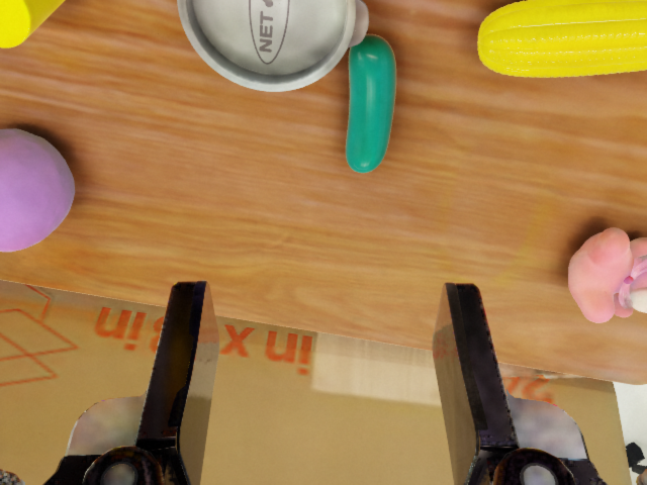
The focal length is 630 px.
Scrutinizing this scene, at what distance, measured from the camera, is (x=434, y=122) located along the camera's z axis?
0.323 m

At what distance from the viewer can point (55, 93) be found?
0.327m

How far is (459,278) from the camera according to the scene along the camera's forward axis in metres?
0.397

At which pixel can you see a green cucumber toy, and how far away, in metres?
(363,62), 0.278 metres

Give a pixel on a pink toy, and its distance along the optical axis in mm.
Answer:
(605, 283), 351 mm

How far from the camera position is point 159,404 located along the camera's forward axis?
0.104 metres

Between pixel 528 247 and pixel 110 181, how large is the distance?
0.248 metres

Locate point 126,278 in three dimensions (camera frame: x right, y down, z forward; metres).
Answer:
(-0.131, 0.024, 0.420)

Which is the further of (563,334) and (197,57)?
(563,334)

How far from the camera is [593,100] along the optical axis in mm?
308

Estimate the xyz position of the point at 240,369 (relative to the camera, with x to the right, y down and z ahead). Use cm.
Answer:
(-5.9, 9.0, 44.7)

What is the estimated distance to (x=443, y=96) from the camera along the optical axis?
0.312 meters

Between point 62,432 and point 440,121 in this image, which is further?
point 62,432

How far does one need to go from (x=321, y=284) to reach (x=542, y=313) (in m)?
0.146

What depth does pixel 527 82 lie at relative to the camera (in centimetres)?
30.4

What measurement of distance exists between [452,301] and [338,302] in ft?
0.990

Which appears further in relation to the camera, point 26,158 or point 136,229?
point 136,229

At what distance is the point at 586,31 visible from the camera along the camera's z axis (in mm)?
254

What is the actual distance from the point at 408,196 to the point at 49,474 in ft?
0.917
